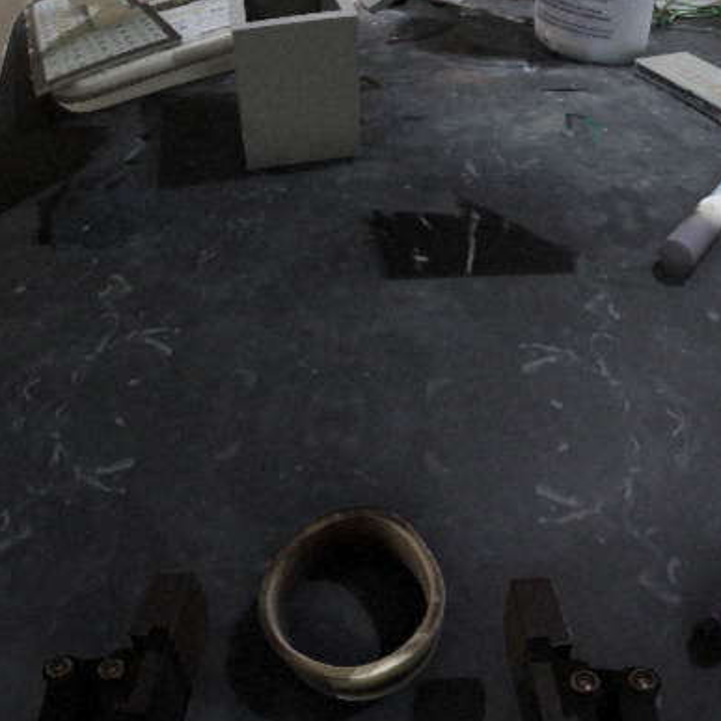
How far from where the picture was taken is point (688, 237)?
0.202 metres

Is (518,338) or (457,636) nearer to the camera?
(457,636)

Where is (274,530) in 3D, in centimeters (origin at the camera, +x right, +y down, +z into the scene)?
(-2.3, 4.6, 15.5)

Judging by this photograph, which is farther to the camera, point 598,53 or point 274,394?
point 598,53

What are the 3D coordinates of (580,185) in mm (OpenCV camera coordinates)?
(101, -78, 250)

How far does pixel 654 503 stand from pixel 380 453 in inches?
3.17

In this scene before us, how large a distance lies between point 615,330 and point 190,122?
241 mm

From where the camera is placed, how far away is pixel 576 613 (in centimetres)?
13.6

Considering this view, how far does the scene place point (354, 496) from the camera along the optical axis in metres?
0.161

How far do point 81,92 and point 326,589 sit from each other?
0.304m

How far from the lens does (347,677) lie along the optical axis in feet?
0.366

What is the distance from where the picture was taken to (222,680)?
5.08 inches

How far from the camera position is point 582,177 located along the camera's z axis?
0.254 m

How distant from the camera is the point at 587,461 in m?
0.164

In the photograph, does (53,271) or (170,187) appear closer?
(53,271)

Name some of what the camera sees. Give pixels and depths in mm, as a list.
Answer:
- flat patterned panel (79, 23): 355 mm
- ring (388, 533): 138 mm
- grey cardboard box (284, 32): 215 mm

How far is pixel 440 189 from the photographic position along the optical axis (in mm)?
249

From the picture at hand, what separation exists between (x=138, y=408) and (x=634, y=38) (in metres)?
0.369
